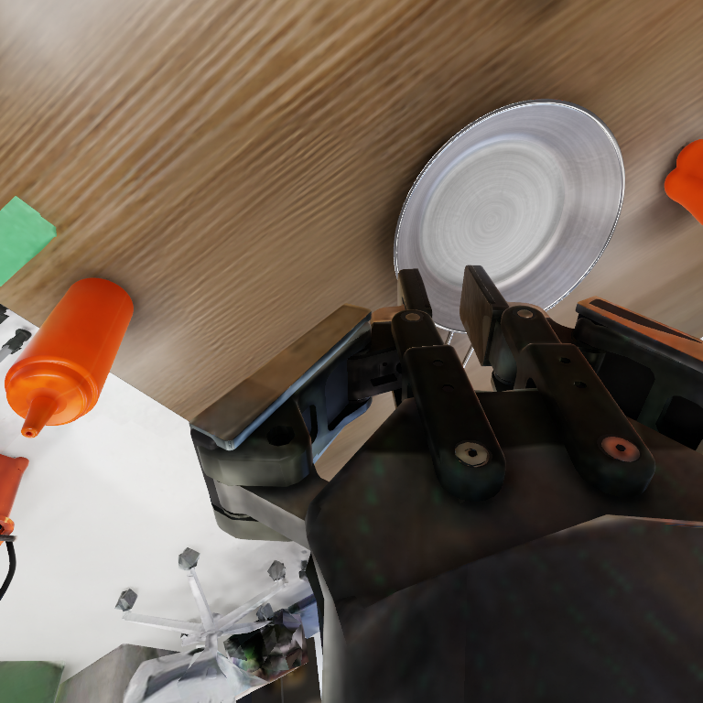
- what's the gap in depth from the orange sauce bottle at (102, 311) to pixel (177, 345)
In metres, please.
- 0.062 meters
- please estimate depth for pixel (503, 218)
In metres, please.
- 0.265 meters
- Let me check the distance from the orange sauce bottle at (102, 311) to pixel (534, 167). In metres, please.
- 0.248 meters
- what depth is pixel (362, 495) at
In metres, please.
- 0.076 meters
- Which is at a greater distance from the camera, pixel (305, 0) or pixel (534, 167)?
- pixel (534, 167)
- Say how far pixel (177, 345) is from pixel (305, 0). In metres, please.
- 0.197 meters
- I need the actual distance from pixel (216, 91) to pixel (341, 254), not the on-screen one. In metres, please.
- 0.104 meters
